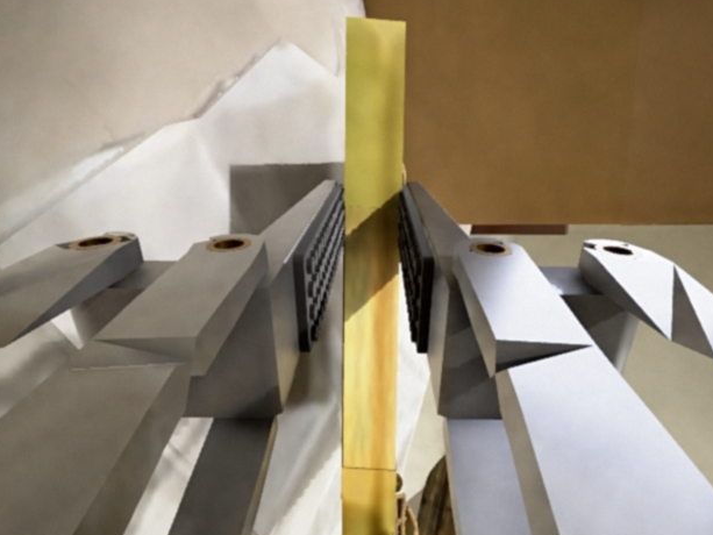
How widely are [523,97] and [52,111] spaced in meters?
0.299

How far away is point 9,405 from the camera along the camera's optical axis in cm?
14.3

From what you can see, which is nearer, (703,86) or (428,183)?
(703,86)

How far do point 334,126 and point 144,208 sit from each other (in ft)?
0.537

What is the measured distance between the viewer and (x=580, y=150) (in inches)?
11.32

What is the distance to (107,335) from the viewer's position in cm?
3.2

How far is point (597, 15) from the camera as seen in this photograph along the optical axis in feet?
0.797

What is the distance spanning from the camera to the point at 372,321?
5.14 inches

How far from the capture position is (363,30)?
0.121 m

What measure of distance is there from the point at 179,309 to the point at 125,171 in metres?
0.162

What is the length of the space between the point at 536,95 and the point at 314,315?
302 millimetres

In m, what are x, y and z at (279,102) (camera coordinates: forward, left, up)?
(0.240, 0.048, 0.105)

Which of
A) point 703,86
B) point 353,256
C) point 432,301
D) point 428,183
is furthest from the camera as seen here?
point 428,183

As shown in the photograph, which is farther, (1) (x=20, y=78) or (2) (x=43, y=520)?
(1) (x=20, y=78)

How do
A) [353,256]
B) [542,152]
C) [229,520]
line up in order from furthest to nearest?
[542,152] > [353,256] > [229,520]

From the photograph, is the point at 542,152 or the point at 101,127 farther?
the point at 542,152

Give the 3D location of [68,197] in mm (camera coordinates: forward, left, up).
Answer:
(152, 110, 27)

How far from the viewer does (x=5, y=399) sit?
14.2 centimetres

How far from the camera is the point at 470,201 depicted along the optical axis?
1.179 feet

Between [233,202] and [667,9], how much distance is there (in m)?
0.301

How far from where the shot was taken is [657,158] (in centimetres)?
26.3

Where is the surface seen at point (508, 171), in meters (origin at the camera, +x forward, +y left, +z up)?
(0.326, -0.140, 0.088)

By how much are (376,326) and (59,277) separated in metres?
0.097
